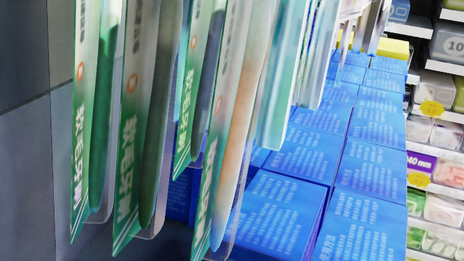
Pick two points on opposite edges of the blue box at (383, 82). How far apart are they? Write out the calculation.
True size: about 7.0 cm
Endpoints: (364, 77), (404, 88)
Apparent size = sqrt((404 - 364)^2 + (88 - 77)^2) = 41 px
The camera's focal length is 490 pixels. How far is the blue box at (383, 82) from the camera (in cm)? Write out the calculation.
Distance = focal length * true size / apparent size = 490 * 7.0 / 41 = 83.7 cm
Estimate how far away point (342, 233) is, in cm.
40.7
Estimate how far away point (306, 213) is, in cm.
42.8
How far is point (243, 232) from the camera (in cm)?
39.2
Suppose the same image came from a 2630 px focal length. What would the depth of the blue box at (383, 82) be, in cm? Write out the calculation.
Distance = focal length * true size / apparent size = 2630 * 7.0 / 41 = 449.0 cm
